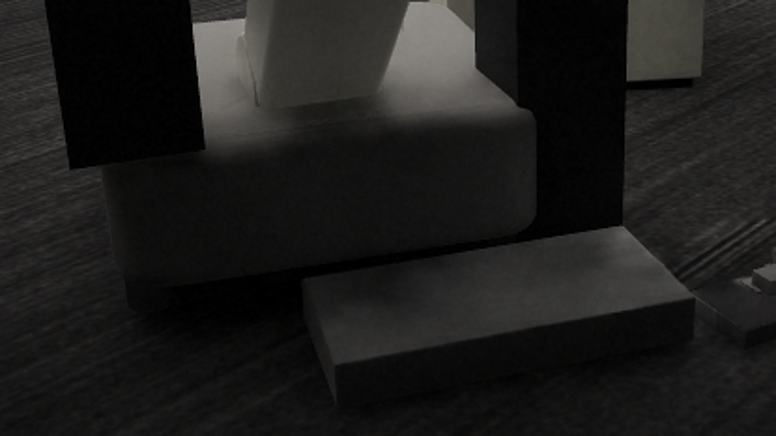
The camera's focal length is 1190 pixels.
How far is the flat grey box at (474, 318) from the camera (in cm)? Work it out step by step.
True span ≈ 40.7 cm
Opposite edges: (314, 345), (680, 284)
Span in the image = sqrt((680 - 314)^2 + (345 - 284)^2) = 371 px
Depth = focal length * true span / span in the image = 1190 * 40.7 / 371 = 130.5 cm
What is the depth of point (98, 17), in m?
1.20
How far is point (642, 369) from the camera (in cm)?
126.2
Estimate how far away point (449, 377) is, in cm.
123.3
